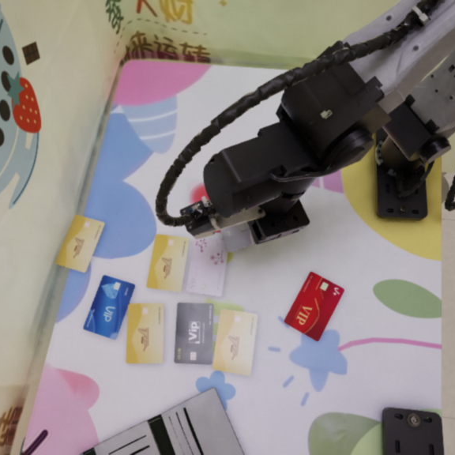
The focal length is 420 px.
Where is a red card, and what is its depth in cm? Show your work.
Location: (313, 302)
Endpoints: (300, 331), (328, 280)
Size in pixels = sqrt((328 - 300)^2 + (331 - 280)^2) = 58 px
Real size ≈ 8.5 cm
Distance from the camera = focal length * real size / size in pixels = 420 * 8.5 / 58 = 61.6 cm
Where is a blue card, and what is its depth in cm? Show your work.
Location: (107, 298)
Endpoints: (99, 334), (119, 279)
Size in pixels = sqrt((119 - 99)^2 + (334 - 279)^2) = 59 px
Real size ≈ 8.6 cm
Distance from the camera = focal length * real size / size in pixels = 420 * 8.6 / 59 = 61.2 cm
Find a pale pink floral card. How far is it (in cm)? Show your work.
Location: (209, 274)
Endpoints: (203, 293), (211, 239)
Size in pixels = sqrt((211 - 203)^2 + (293 - 239)^2) = 55 px
Real size ≈ 8.4 cm
Distance from the camera = focal length * real size / size in pixels = 420 * 8.4 / 55 = 64.1 cm
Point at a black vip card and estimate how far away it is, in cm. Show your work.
Location: (199, 344)
Endpoints: (192, 364), (195, 303)
Size in pixels = sqrt((195 - 192)^2 + (364 - 303)^2) = 61 px
Real size ≈ 8.5 cm
Distance from the camera = focal length * real size / size in pixels = 420 * 8.5 / 61 = 58.5 cm
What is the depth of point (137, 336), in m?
0.614
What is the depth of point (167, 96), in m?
0.739
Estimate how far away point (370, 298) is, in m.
0.601
